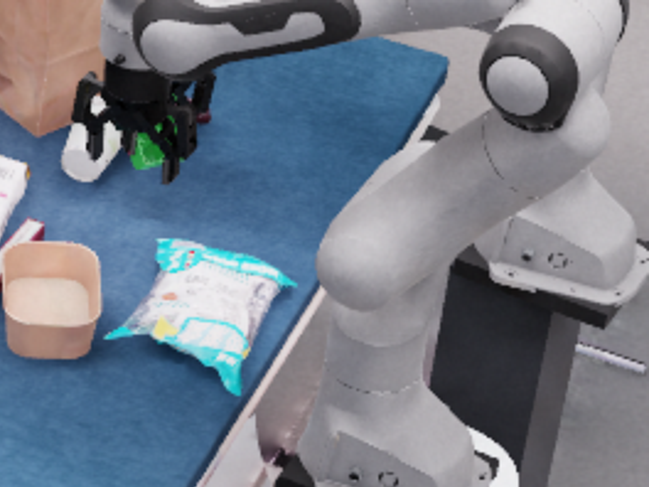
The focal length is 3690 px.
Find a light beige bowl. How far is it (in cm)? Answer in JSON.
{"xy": [50, 328], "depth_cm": 435.1}
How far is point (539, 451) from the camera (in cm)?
477.2
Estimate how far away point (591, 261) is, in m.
4.50
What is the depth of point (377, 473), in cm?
417.1
